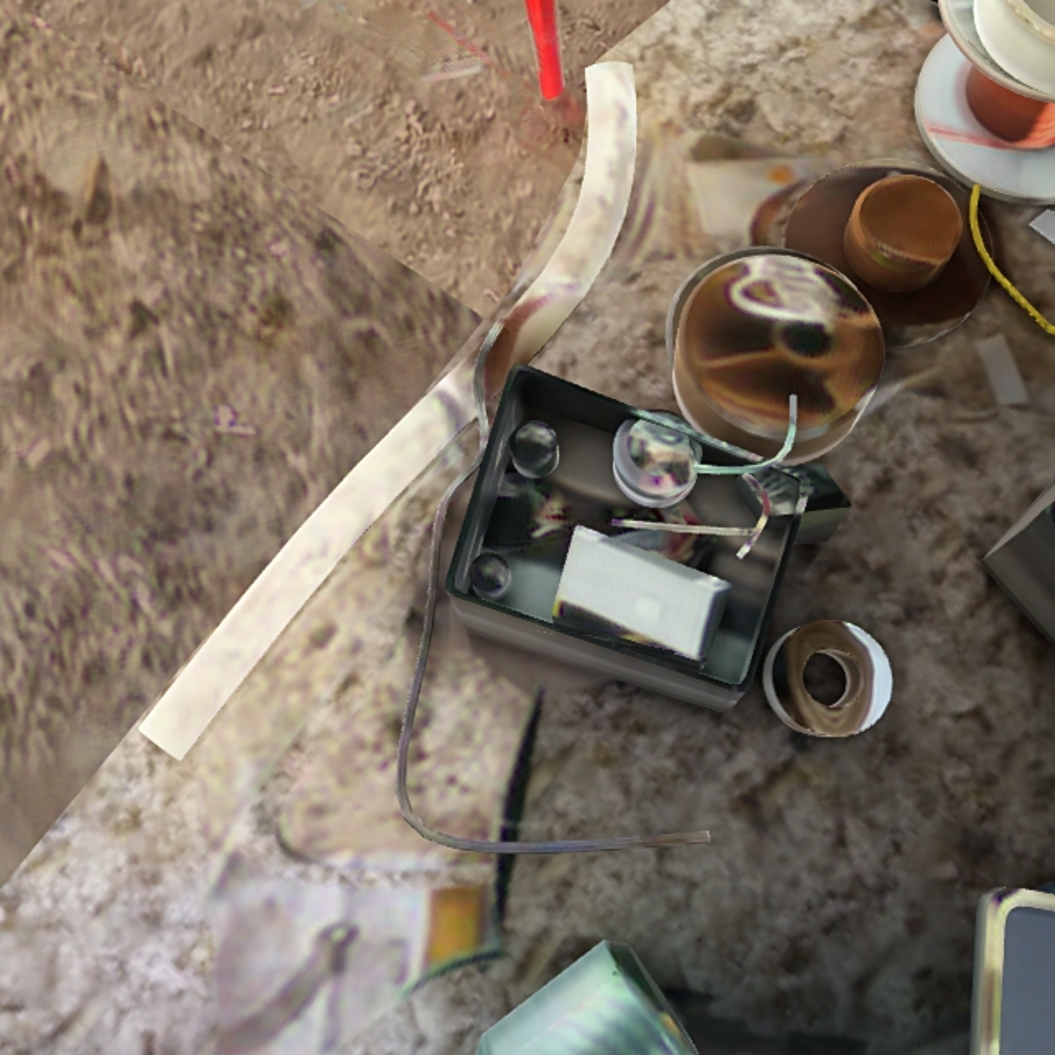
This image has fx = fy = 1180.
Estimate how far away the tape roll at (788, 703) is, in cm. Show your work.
True size ≈ 5.8 cm
Opposite edges: (761, 678), (891, 678)
Apparent size = 891 - 761 = 130 px
Distance = focal length * true size / apparent size = 1180 * 5.8 / 130 = 52.6 cm
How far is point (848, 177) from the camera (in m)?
0.629
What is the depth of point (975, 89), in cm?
62.2
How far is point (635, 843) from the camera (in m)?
0.489
